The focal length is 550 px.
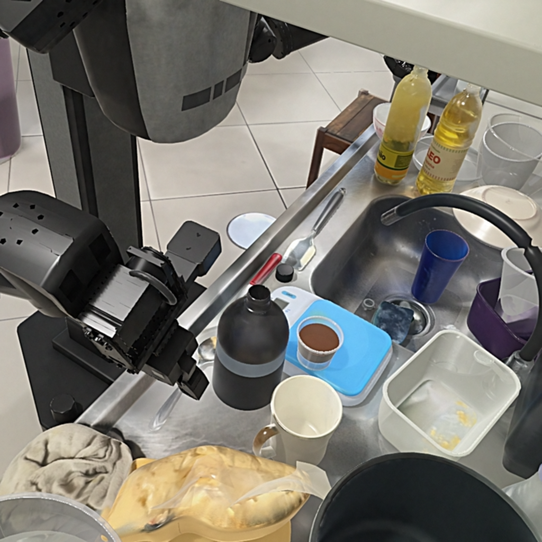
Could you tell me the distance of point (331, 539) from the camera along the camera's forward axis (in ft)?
2.084

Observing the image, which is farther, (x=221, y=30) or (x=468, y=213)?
(x=468, y=213)

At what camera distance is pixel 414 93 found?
1.033 meters

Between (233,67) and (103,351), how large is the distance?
47.2 cm

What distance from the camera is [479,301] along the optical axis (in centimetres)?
85.3

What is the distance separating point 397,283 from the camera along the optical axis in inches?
44.98

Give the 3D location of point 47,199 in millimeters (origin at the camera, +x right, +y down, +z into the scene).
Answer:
(-197, -63, 483)

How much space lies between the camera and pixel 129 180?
1.109 m

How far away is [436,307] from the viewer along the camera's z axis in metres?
1.107

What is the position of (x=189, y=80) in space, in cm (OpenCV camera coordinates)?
(-10.9, -25.5, 73.1)

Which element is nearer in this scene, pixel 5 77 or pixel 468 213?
pixel 468 213

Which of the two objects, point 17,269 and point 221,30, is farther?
point 221,30

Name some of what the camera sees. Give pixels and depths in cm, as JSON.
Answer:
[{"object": "metal spatula", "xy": [297, 253], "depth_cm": 98.5}, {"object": "yellow oil bottle", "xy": [461, 134], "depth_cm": 104.0}, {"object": "black bottle", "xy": [254, 363], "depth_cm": 66.6}, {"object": "blue tumbler", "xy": [444, 255], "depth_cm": 108.0}, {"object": "metal spoon", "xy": [155, 421], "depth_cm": 71.9}, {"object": "white tub", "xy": [447, 400], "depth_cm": 79.5}]

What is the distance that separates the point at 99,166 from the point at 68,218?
579 millimetres

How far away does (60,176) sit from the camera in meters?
1.025

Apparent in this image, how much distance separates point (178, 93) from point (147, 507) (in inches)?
20.14

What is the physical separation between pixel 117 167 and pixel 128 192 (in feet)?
0.250

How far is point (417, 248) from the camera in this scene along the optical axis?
3.904 ft
